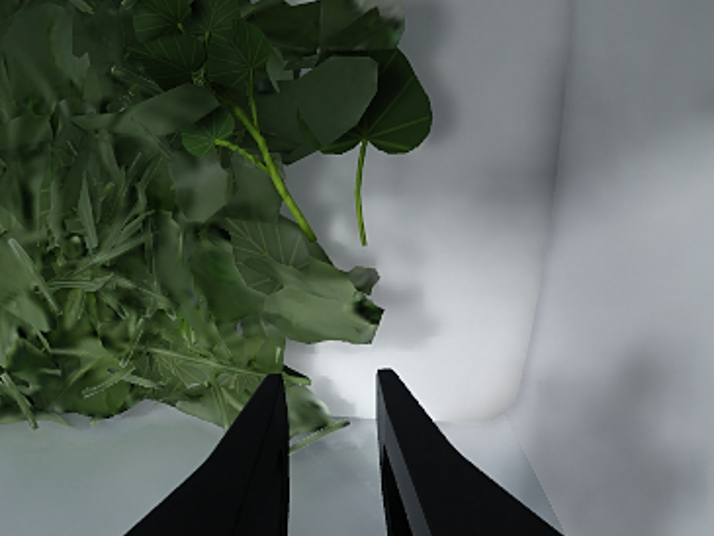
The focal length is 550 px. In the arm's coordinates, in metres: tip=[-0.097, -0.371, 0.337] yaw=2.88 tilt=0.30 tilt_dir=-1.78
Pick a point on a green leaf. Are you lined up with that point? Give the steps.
Green leaf: pixel (398, 114)
Going straight down, the gripper lands at: (331, 196)
Gap right in the picture ≈ 0.038 m
Gap up in the picture ≈ 0.054 m
Picture right, in the arm's axes = (cos(yaw), sin(yaw)) = (cos(2.88), sin(2.88)) = (-0.966, 0.259)
Picture up, in the arm's axes = (-sin(yaw), cos(yaw)) = (-0.259, -0.966)
Move = gap right × picture right + gap up × picture up = 0.038 × (-0.966, 0.259) + 0.054 × (-0.259, -0.966) = (-0.051, -0.042) m
Goal = tip + move = (-0.097, -0.371) + (-0.051, -0.042) = (-0.148, -0.413) m
Distance to move = √((-0.051)² + (-0.042)²) = 0.066 m
Lined up (within 0.02 m)? 0.066 ≥ 0.02, so no
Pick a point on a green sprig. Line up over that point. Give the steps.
Green sprig: pixel (212, 8)
Going straight down, the gripper lands at: (331, 196)
Gap right in the picture ≈ -0.059 m
Gap up in the picture ≈ 0.119 m
Picture right, in the arm's axes = (cos(yaw), sin(yaw)) = (cos(2.88), sin(2.88)) = (-0.966, 0.259)
Picture up, in the arm's axes = (-sin(yaw), cos(yaw)) = (-0.259, -0.966)
Move = gap right × picture right + gap up × picture up = -0.059 × (-0.966, 0.259) + 0.119 × (-0.259, -0.966) = (0.026, -0.130) m
Goal = tip + move = (-0.097, -0.371) + (0.026, -0.130) = (-0.071, -0.501) m
Distance to move = √(0.026² + (-0.130)²) = 0.133 m
Already lined up (within 0.02 m)? 0.133 ≥ 0.02, so no
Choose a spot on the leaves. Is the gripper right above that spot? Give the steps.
Leaves: pixel (57, 126)
Going straight down, the gripper lands at: (331, 196)
Gap right in the picture ≈ -0.157 m
Gap up in the picture ≈ 0.062 m
Picture right, in the arm's axes = (cos(yaw), sin(yaw)) = (cos(2.88), sin(2.88)) = (-0.966, 0.259)
Picture up, in the arm's axes = (-sin(yaw), cos(yaw)) = (-0.259, -0.966)
Move = gap right × picture right + gap up × picture up = -0.157 × (-0.966, 0.259) + 0.062 × (-0.259, -0.966) = (0.136, -0.101) m
Goal = tip + move = (-0.097, -0.371) + (0.136, -0.101) = (0.039, -0.472) m
Distance to move = √(0.136² + (-0.101)²) = 0.169 m
Lined up (within 0.02 m)? 0.169 ≥ 0.02, so no
